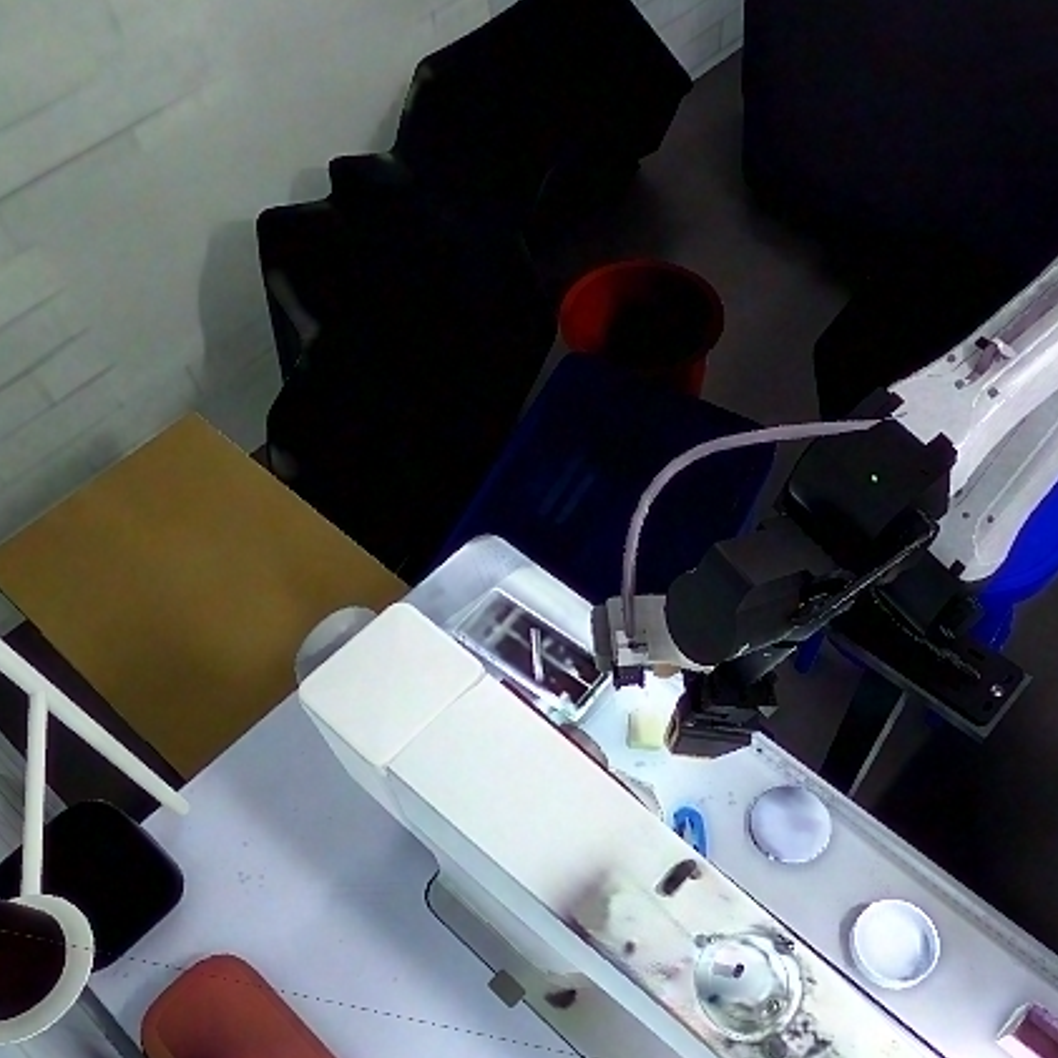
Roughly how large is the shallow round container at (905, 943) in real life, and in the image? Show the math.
True size ≈ 7.0 cm
Opposite edges: (863, 974), (924, 913)
Size in pixels = √((924 - 863)² + (974 - 913)²) = 86 px
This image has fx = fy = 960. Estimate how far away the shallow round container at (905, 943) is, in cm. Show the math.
Depth = focal length × true size / size in pixels = 960 × 7.0 / 86 = 78.1 cm
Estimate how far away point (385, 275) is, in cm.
137.4
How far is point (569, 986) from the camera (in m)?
0.76
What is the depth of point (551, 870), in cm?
57.0
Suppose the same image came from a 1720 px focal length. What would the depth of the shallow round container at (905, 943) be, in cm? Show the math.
Depth = focal length × true size / size in pixels = 1720 × 7.0 / 86 = 140.0 cm
